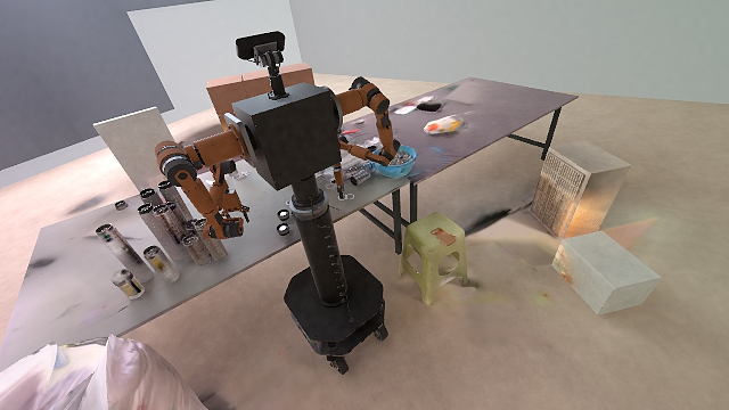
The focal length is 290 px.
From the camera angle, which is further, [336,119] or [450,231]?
[450,231]

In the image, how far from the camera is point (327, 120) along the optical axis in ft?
3.340

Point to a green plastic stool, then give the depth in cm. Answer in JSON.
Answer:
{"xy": [424, 240], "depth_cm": 175.6}

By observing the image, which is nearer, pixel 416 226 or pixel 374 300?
pixel 374 300

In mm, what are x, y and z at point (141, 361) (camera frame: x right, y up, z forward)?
(-825, -580, 1091)

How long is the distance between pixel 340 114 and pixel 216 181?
0.613 metres

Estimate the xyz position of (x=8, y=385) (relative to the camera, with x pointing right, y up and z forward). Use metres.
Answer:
(-1.192, -0.605, 0.986)

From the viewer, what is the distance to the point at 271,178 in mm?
990

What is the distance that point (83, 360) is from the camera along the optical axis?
3.699 ft

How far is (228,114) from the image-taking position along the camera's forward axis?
937mm

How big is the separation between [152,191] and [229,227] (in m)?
0.541

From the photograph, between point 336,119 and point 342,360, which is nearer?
point 336,119

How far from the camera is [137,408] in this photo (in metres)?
1.037

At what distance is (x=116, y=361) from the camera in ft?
3.375

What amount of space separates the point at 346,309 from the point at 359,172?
0.841m

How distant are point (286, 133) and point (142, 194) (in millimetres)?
928

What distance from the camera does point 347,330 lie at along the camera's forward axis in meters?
1.424

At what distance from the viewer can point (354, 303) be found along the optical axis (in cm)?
154.1
